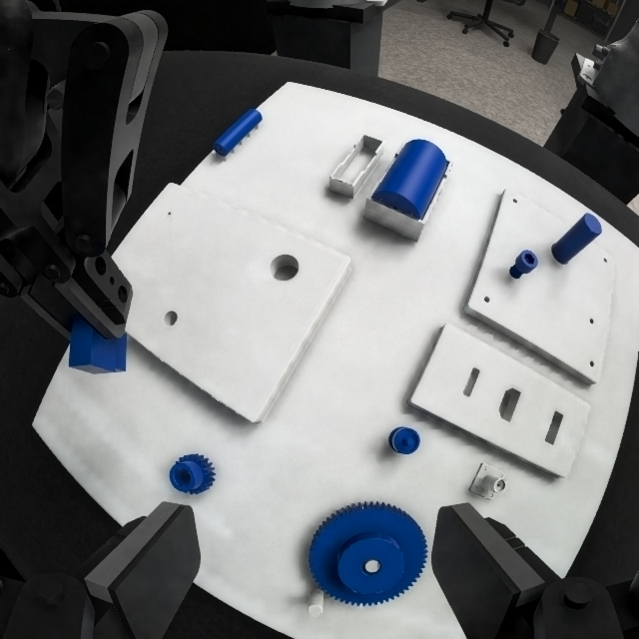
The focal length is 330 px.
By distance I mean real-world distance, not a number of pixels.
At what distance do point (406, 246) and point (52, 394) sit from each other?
272 mm

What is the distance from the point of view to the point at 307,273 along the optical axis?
18.1cm

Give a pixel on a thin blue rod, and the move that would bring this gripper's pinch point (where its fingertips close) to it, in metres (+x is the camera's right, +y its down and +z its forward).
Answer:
(233, 137), offset (-0.067, -0.200, 0.157)

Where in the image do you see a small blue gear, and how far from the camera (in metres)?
(192,467), 0.144 metres

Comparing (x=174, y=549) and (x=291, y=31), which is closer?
(x=174, y=549)

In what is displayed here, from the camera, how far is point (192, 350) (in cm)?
16.9

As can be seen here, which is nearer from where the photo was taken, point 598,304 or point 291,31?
point 598,304

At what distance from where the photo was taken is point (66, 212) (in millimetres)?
58

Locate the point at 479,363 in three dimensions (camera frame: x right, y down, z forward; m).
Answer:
(0.089, 0.025, 0.165)

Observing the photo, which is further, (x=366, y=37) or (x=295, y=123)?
(x=366, y=37)

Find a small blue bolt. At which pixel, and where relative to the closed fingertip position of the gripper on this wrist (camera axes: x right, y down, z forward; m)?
[522,267], offset (0.121, -0.087, 0.099)

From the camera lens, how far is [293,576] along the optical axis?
0.140m

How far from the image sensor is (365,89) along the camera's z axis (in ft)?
0.870

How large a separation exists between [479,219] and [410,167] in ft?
0.219

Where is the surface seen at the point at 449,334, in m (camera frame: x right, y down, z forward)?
(0.072, 0.009, 0.171)

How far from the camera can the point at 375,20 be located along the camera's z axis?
1.258ft

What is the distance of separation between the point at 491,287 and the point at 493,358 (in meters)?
0.045

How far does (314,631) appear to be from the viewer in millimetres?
127

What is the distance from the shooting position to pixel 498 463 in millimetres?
154

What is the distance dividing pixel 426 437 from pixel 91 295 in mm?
169

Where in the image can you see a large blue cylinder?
(398,189)
